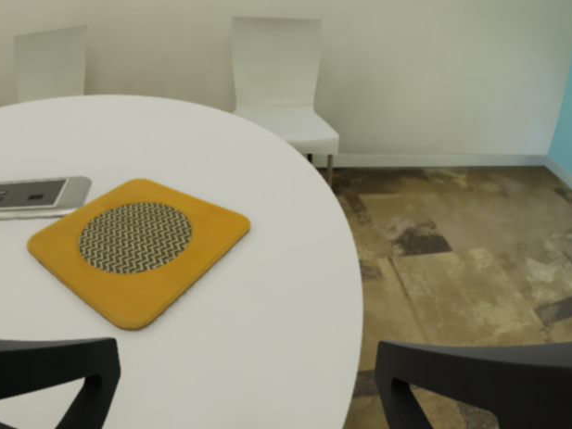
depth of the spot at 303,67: 1.52 m
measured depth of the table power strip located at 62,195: 0.31 m
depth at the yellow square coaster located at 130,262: 0.25 m
